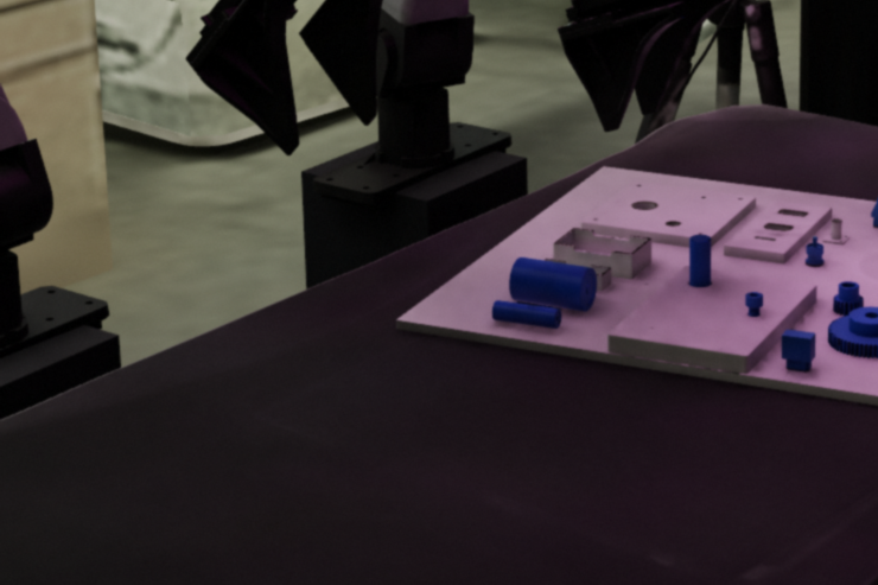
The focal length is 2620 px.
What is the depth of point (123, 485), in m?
1.668
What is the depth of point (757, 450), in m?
1.713
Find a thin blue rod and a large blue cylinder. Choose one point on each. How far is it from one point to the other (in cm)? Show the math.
Thin blue rod: pixel (521, 317), depth ≈ 189.9 cm
Large blue cylinder: pixel (540, 278), depth ≈ 192.5 cm
Offset in the image plane ≈ 3.0 cm
Depth offset = 192.5 − 189.9 = 2.6 cm
Straight-line distance = √(offset in the image plane² + depth offset²) = √(3.0² + 2.6²) = 4.0 cm
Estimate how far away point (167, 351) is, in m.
1.880
